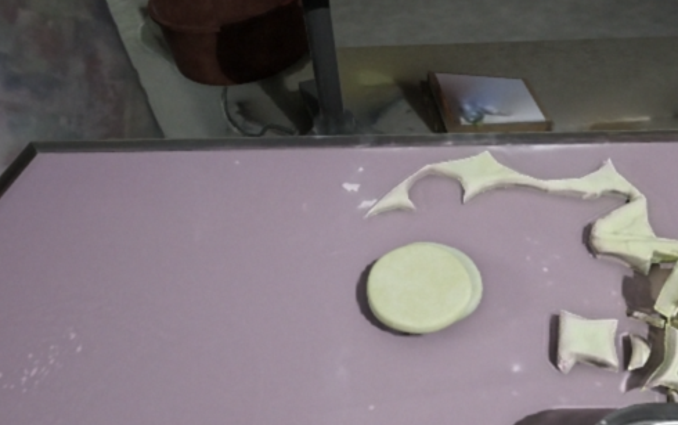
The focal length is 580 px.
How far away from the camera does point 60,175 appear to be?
0.591 metres

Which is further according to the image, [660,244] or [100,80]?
[100,80]

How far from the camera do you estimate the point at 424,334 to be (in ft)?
1.328

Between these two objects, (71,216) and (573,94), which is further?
(573,94)

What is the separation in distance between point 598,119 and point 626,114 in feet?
0.275

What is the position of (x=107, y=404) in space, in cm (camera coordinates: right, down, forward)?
(-15.2, 12.6, 39.8)

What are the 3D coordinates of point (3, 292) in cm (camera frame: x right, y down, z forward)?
(-26.9, 6.3, 48.4)

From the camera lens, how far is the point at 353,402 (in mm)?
376

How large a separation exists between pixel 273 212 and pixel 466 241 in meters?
0.169

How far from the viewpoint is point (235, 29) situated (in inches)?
72.95

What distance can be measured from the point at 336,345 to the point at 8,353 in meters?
0.240

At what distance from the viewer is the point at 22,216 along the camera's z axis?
55.1 cm

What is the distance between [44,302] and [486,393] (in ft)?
1.118

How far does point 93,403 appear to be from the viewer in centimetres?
40.0

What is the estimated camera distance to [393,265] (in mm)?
427

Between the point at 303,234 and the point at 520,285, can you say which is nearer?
the point at 520,285

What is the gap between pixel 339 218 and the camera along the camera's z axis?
1.633 feet
